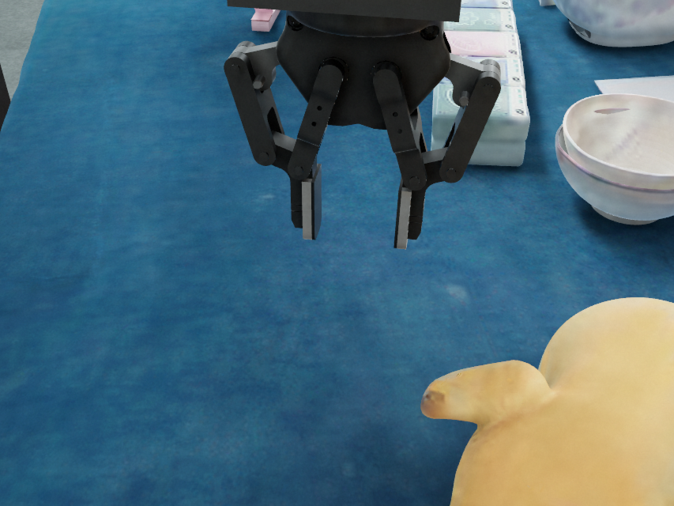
Question: how far away is the surface at (21,371) from the camera in this shot
(in inches) Format: JSON
Answer: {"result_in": 20.4}

Question: How far is the beige bowl at pixel (641,152) from where the picture was taken (inches)? Format: JSON
Answer: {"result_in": 26.1}

Question: distance camera the surface at (74,211)
(in inches) Format: JSON
Answer: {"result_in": 25.6}

Question: Depth order question: does the surface at (47,411) come after the surface at (518,28) going away from the camera? Format: JSON
Answer: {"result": false}

